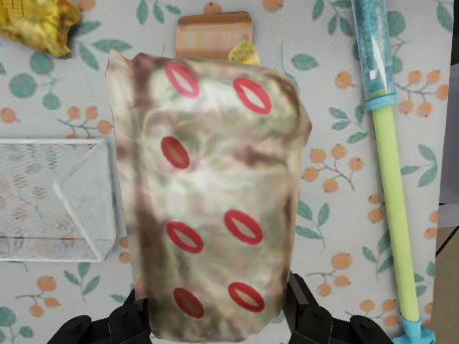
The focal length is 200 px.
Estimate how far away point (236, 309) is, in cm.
11.1
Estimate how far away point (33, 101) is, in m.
0.27
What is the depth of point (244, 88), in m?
0.09
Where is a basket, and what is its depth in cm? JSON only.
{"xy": [2, 198], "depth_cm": 28.5}
